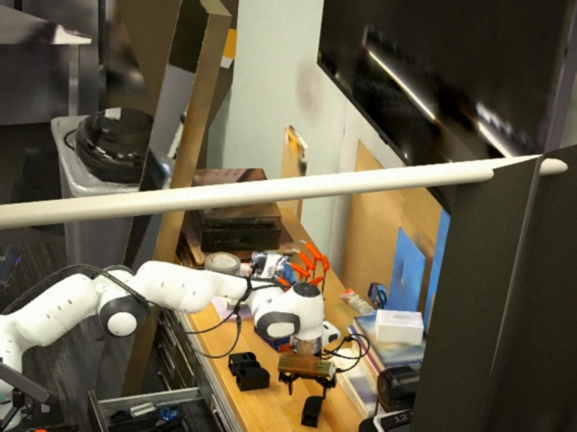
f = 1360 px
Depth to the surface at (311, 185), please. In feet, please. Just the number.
6.7
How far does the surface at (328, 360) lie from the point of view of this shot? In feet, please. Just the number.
12.6
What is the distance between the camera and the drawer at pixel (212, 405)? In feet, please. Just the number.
12.5
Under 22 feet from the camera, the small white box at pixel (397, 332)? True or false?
true
